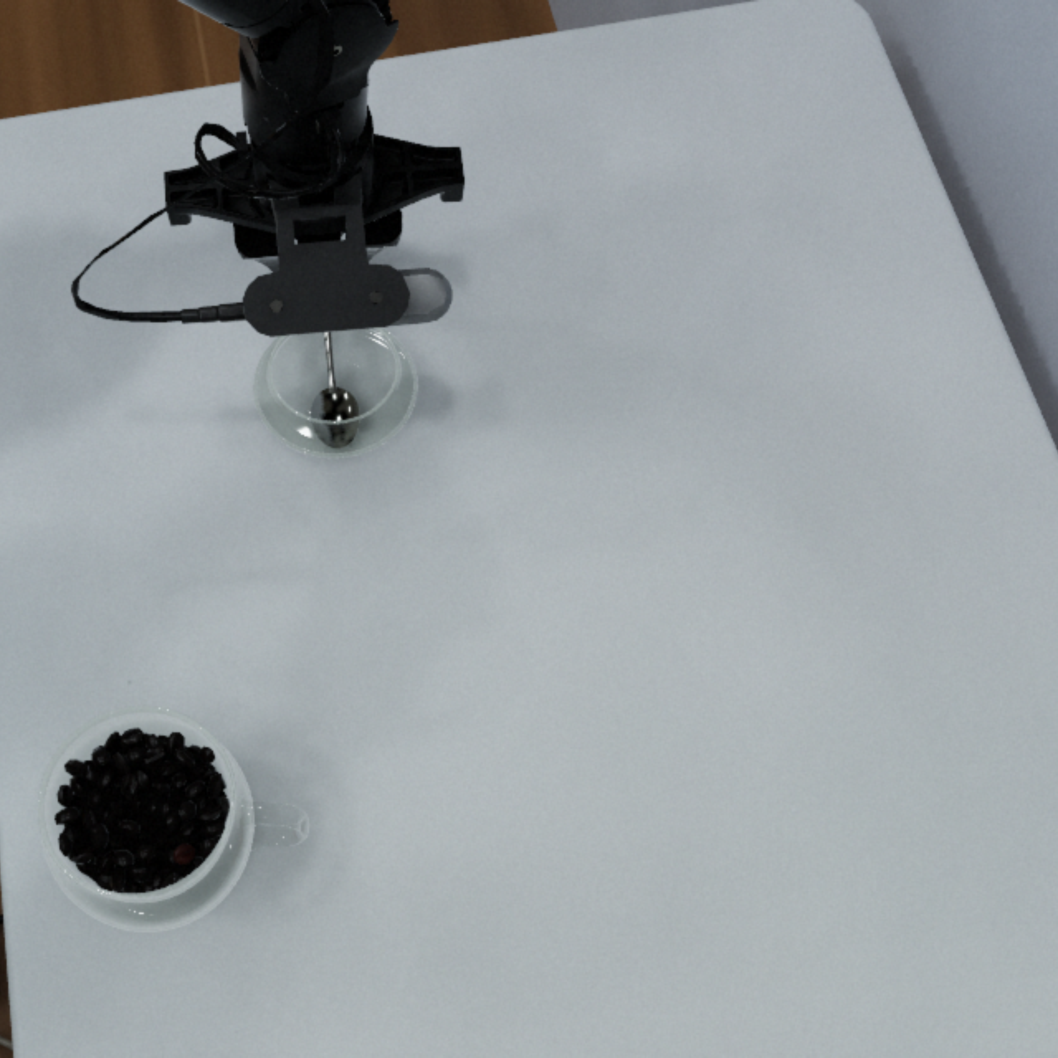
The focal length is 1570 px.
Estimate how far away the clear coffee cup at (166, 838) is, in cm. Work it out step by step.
True size ~ 10.0 cm
Edges: (59, 747), (229, 891)
Size in pixels = sqrt((229 - 59)**2 + (891 - 747)**2) = 223 px
Depth = focal length * true size / size in pixels = 1570 * 10.0 / 223 = 70.4 cm
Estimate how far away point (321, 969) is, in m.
0.730
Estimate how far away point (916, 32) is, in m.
1.003
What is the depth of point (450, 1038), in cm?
71.4
